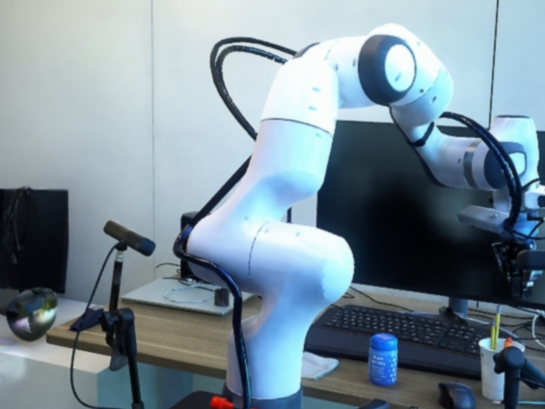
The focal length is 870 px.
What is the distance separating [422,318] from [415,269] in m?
0.142

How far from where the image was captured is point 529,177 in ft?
5.387

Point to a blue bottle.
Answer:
[382, 370]

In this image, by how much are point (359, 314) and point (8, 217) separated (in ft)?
3.978

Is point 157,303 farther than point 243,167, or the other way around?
point 157,303

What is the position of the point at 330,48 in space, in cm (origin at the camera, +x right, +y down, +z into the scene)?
(8.9, -23.8, 133.8)

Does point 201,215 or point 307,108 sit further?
point 201,215

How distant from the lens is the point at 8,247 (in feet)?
9.023

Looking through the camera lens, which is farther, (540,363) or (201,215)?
(540,363)

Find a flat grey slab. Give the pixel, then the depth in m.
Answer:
(207,309), 2.263 m

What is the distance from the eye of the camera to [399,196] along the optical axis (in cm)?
218.1

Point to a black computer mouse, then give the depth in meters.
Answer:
[449, 393], 1.719 meters

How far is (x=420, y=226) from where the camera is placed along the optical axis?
7.115 feet

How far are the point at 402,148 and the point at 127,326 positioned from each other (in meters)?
0.906

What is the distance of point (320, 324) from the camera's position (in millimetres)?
2109

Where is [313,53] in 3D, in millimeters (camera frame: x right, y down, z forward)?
(64, -235, 1358)

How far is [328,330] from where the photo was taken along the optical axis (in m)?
2.073

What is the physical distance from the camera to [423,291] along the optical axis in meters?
2.188

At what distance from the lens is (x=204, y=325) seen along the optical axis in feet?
7.186

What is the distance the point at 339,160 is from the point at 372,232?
8.02 inches
